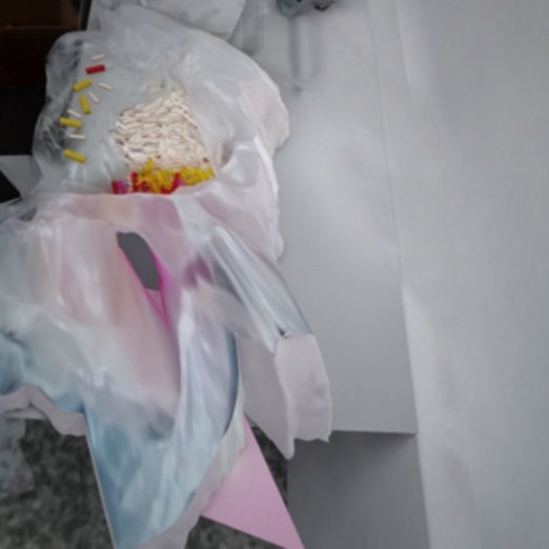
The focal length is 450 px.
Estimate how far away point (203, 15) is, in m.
1.24
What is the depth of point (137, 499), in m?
0.72
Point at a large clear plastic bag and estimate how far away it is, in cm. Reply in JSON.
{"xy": [226, 104], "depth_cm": 91.8}
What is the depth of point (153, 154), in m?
1.05
